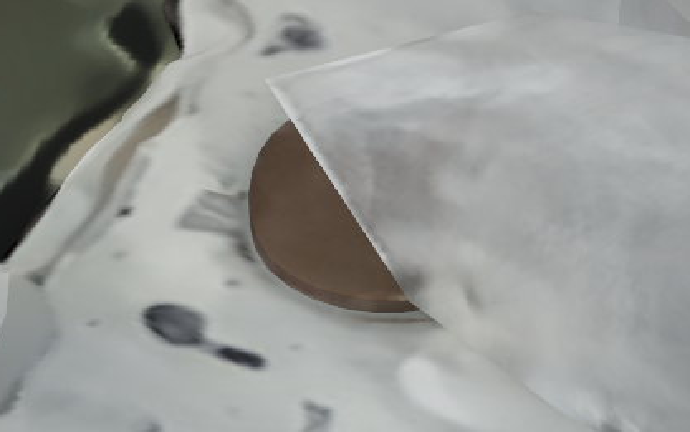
depth to the spot at pixel [340, 244]	76.6 cm
sensor-to-crumpled plastic bag at [677, 174] distance	72.0 cm
the spot at pixel [298, 297] distance from the crumpled plastic bag at [677, 174]	13.4 cm
range to the spot at pixel [113, 154]	79.7 cm
the spot at pixel [298, 297] camera distance	76.0 cm
viewer distance to the spot at pixel [272, 148]	79.4 cm
the spot at pixel [118, 429] range from camera	72.1 cm
